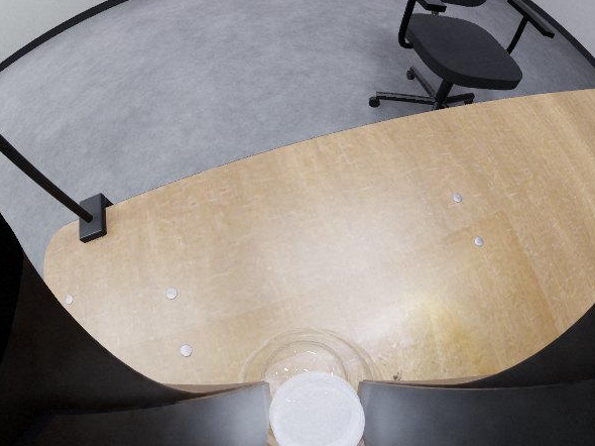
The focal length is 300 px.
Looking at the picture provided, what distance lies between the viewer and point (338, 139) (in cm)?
38.0

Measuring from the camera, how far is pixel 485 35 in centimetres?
97.5

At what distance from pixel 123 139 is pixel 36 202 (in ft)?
2.041

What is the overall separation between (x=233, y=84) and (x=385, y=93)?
79.1 cm

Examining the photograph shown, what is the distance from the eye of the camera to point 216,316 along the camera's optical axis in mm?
292

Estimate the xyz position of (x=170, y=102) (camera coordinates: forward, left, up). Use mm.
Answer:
(1418, 680, 643)

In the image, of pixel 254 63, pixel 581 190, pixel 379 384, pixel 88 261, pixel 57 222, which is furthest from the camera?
pixel 254 63

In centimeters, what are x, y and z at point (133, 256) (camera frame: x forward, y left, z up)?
(31.6, 19.4, -4.0)

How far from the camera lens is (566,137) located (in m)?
0.402

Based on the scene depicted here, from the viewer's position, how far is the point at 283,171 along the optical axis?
1.181 feet

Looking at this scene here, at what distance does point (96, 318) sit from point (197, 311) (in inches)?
5.25

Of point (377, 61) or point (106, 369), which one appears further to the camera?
point (377, 61)

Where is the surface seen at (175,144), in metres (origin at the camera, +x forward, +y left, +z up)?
(1.298, 0.573, 0.366)

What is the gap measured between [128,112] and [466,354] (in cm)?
176.8

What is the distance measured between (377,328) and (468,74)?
0.980m

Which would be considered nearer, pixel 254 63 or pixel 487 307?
pixel 487 307

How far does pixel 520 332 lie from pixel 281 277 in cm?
29.7

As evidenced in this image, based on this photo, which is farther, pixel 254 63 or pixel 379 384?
pixel 254 63

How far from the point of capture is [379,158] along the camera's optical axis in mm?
368

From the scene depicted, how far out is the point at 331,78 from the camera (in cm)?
147.2

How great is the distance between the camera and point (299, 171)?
0.360m

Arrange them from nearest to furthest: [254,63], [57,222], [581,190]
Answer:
[581,190], [57,222], [254,63]

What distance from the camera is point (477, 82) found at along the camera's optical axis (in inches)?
33.67
